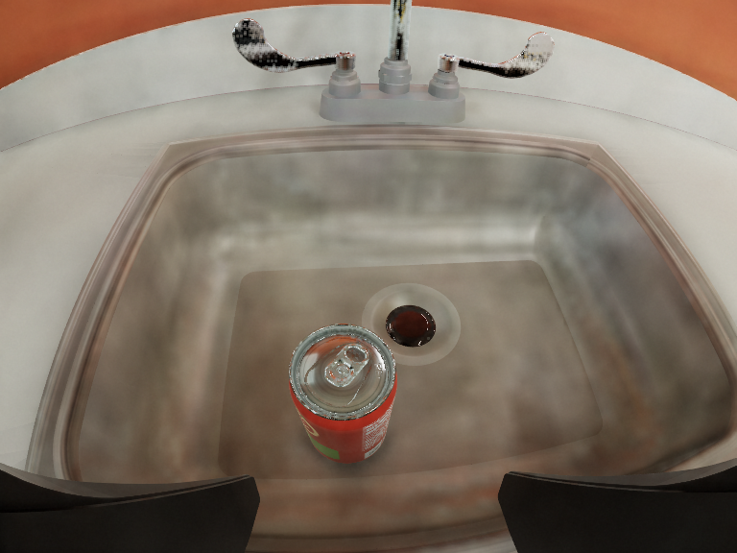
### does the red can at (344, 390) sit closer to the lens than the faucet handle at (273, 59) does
Yep.

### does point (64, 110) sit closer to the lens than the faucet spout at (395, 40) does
Nope.

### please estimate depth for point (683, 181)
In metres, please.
0.32

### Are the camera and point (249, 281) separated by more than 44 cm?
Nope.

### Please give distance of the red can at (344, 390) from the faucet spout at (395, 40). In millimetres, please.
303

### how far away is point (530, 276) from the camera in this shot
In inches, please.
14

